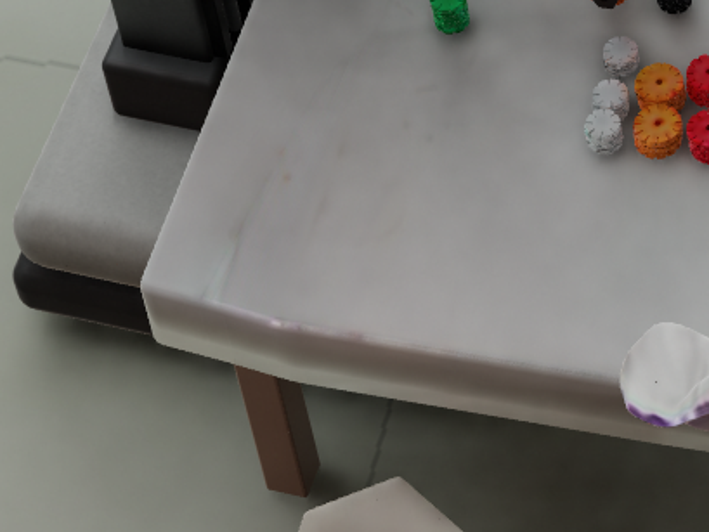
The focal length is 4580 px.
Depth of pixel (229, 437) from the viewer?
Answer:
Approx. 4.69 m.
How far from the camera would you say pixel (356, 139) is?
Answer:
Approx. 4.31 m.
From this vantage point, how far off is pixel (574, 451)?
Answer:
Approx. 4.63 m.
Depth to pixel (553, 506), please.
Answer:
Approx. 4.60 m.
